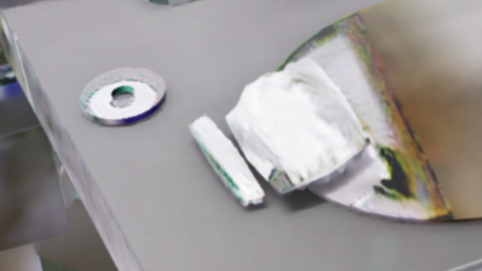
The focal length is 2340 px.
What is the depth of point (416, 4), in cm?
69.5
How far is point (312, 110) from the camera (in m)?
0.640
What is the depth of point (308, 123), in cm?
63.7
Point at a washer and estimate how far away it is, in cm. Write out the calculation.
Pixel: (103, 110)
Opposite edges: (82, 106), (165, 85)
Apparent size = sqrt((165 - 82)^2 + (106 - 85)^2) = 86 px
True size: about 2.5 cm
Depth = focal length * true size / apparent size = 2340 * 2.5 / 86 = 68.0 cm
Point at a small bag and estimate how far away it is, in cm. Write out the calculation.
Pixel: (306, 143)
Opposite edges: (246, 157), (345, 98)
Apparent size = sqrt((345 - 246)^2 + (157 - 98)^2) = 115 px
True size: about 3.2 cm
Depth = focal length * true size / apparent size = 2340 * 3.2 / 115 = 65.1 cm
